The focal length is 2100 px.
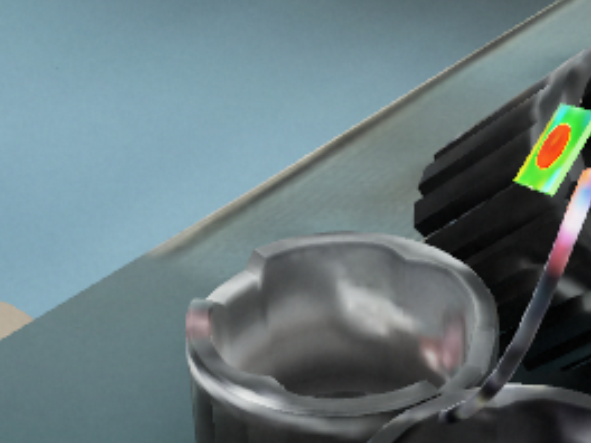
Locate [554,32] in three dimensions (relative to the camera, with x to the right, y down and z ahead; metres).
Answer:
(0.076, -0.056, 0.621)

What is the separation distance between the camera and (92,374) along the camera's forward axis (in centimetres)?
49.0

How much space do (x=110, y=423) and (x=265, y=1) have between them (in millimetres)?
1743

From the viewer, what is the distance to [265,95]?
202.9 cm

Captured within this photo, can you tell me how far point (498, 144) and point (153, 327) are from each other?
102mm

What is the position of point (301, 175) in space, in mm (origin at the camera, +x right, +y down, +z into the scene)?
(1, -12, 560)

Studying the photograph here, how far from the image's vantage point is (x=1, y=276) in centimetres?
178.7

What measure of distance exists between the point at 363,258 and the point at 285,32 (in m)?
1.714

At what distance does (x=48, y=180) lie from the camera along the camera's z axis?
1.915 m

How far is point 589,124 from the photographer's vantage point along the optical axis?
1.028 feet

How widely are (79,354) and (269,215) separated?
73 millimetres

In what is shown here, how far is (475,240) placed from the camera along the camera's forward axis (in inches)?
17.87

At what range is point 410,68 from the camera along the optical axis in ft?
6.764

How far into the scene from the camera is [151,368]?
0.491 metres

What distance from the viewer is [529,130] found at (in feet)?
1.446

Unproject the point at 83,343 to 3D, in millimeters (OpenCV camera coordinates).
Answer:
(-50, 29, 500)

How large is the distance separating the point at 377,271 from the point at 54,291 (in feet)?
4.429
